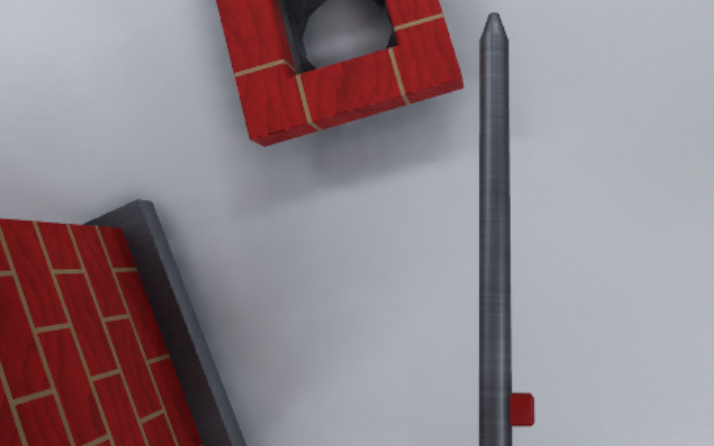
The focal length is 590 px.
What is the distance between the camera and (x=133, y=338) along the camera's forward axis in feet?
0.785

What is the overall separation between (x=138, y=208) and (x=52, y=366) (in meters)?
0.078

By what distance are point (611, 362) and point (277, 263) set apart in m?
0.140

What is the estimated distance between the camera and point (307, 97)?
22.7cm

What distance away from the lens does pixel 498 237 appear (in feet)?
0.353

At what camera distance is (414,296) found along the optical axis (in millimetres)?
244

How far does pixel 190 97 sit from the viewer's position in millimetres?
271

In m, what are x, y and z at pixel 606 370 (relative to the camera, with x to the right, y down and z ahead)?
(0.100, 0.058, 0.224)

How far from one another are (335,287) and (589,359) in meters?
0.106

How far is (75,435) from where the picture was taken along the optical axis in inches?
7.73

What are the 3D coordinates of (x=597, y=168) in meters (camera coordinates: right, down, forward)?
(0.100, -0.023, 0.229)

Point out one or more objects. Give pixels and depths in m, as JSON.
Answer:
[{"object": "chimney breast", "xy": [83, 440], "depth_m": 0.198}]

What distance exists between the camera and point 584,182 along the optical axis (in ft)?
0.754

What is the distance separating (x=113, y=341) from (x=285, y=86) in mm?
105

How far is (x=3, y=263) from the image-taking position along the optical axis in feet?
0.655
